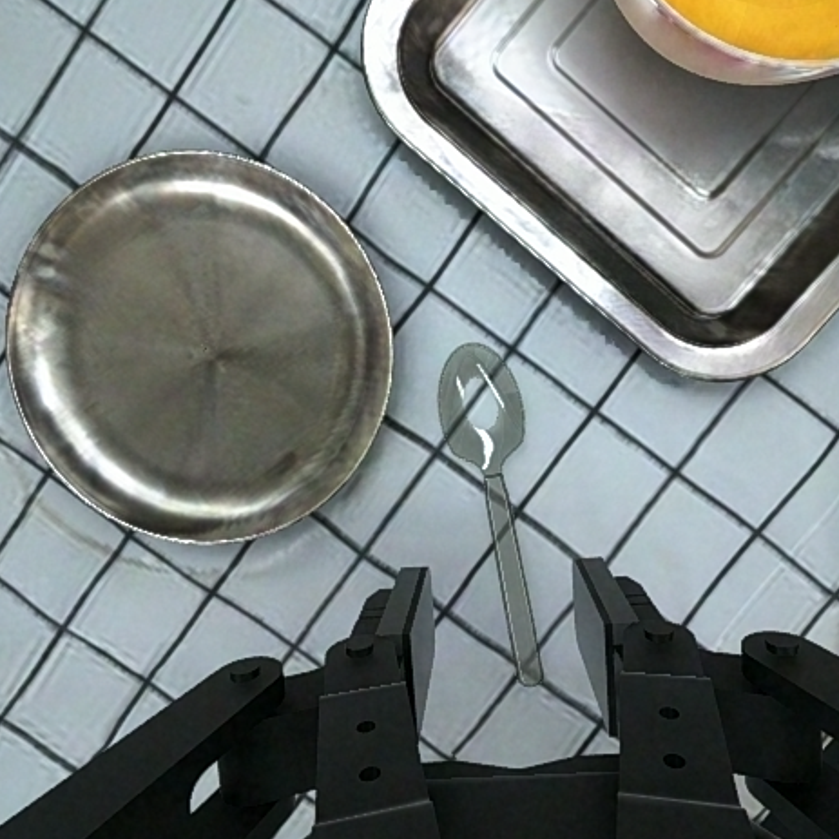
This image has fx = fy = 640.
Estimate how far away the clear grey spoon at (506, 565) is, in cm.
24.6
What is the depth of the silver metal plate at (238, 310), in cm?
22.8
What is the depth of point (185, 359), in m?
0.24
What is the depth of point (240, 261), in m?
0.23
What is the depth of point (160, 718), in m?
0.10
